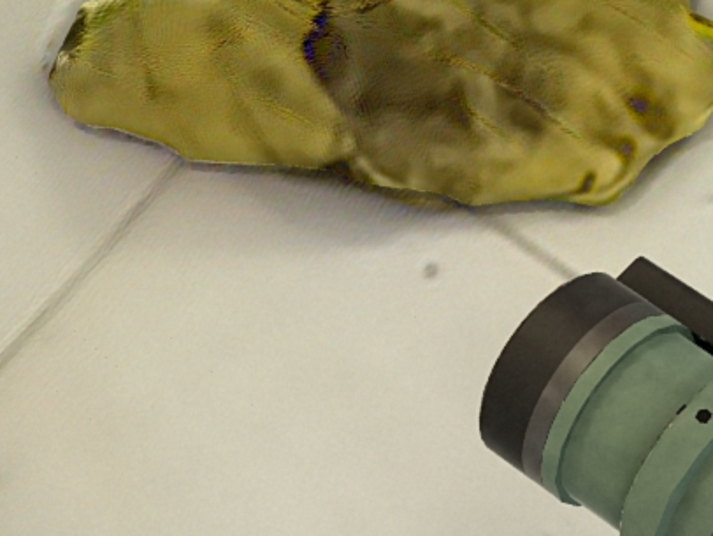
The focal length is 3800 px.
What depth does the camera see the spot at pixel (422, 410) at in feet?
5.9

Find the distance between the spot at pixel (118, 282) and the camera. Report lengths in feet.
6.0

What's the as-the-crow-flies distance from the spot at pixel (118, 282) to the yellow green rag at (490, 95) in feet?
0.7

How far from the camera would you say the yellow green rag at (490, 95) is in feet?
6.1

